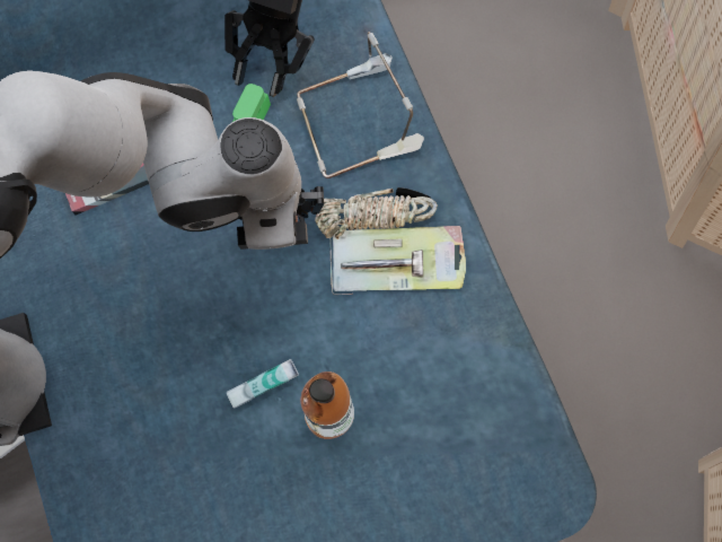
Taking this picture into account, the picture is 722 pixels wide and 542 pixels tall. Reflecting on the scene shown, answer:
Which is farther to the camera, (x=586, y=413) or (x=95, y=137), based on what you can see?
(x=586, y=413)

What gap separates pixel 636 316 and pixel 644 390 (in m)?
0.157

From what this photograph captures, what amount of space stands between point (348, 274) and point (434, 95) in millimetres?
1002

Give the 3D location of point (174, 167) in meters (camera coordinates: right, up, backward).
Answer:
(-0.222, 0.123, -1.301)

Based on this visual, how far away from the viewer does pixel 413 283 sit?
158.0cm

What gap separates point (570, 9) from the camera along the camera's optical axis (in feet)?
8.316

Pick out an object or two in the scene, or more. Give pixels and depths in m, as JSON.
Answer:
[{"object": "yellow razor blister pack", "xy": [372, 251], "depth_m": 1.597}]

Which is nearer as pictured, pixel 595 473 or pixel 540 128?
pixel 595 473

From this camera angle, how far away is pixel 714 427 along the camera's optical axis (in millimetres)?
2243

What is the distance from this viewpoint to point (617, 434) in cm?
224.7

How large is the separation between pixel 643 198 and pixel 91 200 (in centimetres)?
127.5

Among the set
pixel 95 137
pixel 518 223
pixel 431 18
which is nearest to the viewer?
pixel 95 137

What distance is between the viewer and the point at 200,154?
4.298 ft

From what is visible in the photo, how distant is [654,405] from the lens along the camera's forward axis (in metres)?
2.261

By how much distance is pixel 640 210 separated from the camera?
238.5 centimetres

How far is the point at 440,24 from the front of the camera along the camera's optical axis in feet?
8.326

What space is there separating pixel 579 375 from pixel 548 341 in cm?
9.4

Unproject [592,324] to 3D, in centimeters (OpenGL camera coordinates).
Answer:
(49.1, -11.4, -231.6)
